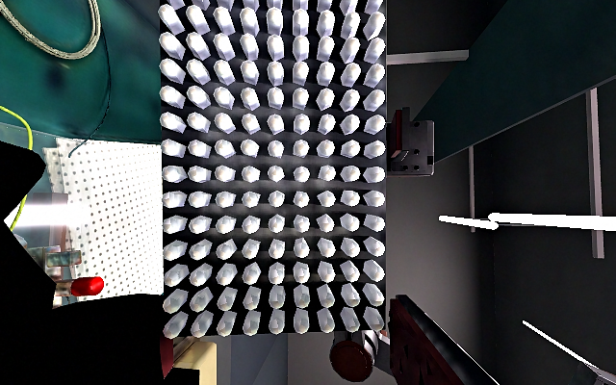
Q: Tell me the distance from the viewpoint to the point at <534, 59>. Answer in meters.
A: 1.014 m or so.
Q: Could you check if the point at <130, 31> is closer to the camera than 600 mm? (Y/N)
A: Y
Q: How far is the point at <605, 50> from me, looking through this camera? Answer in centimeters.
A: 73.7 cm from the camera.
